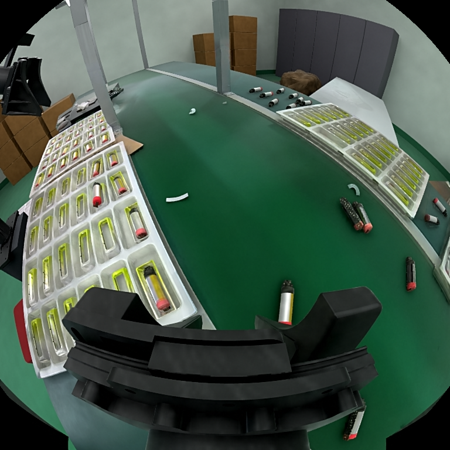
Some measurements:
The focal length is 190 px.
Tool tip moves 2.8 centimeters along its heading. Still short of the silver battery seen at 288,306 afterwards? yes
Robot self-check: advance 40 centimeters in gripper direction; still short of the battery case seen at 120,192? no
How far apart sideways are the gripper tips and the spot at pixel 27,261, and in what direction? 40.8 centimeters to the left
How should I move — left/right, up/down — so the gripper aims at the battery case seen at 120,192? 20.0 centimeters to the left / 6.4 centimeters up
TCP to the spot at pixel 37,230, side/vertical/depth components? 42.7 centimeters to the left / 1.1 centimeters up / 14.1 centimeters forward
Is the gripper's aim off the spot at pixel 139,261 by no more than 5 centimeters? no
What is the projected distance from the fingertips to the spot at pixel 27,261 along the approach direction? approx. 7.4 centimeters
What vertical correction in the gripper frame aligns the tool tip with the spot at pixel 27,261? 2.8 centimeters down
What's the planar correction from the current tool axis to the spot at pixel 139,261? 13.0 centimeters to the left / 1.8 centimeters down
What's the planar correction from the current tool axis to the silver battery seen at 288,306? 7.4 centimeters to the right / 4.3 centimeters down
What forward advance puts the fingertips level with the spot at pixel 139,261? approx. 10.9 centimeters
